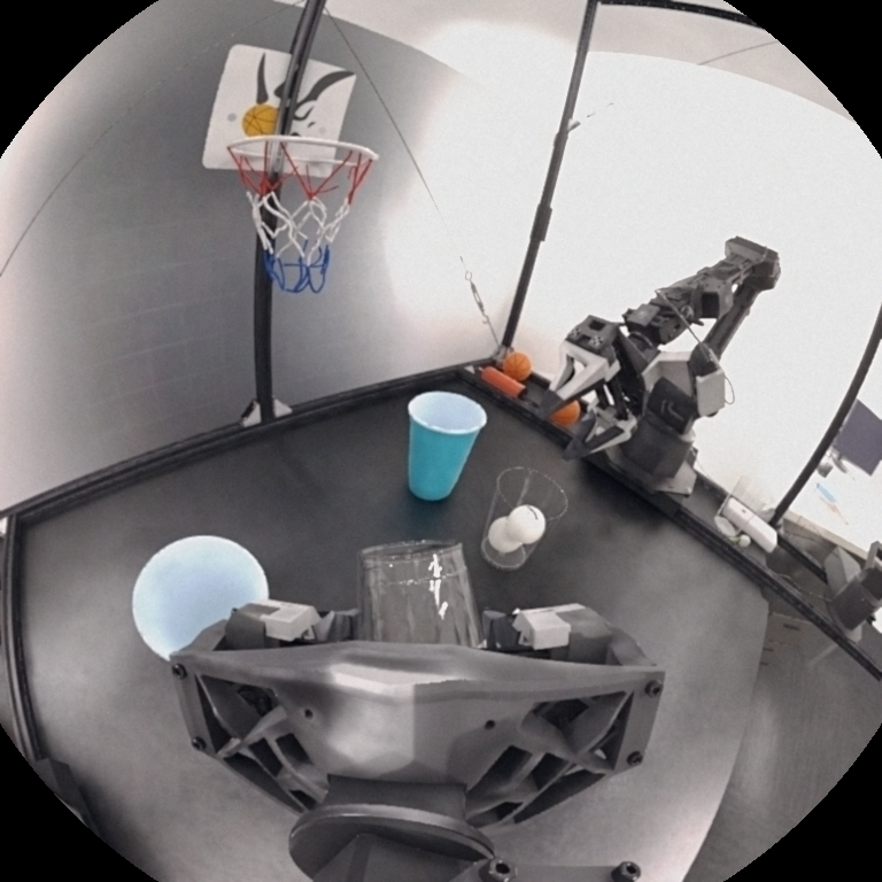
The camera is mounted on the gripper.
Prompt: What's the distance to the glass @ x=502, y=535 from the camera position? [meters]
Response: 0.35 meters

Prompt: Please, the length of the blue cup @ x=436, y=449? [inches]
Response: 5 inches

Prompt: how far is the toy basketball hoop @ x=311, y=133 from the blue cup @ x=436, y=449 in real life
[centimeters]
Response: 40 centimeters

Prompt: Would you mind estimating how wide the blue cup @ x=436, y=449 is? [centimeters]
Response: 7 centimeters

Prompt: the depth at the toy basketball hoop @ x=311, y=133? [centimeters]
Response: 29 centimeters

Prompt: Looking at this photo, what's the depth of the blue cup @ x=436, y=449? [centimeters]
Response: 39 centimeters

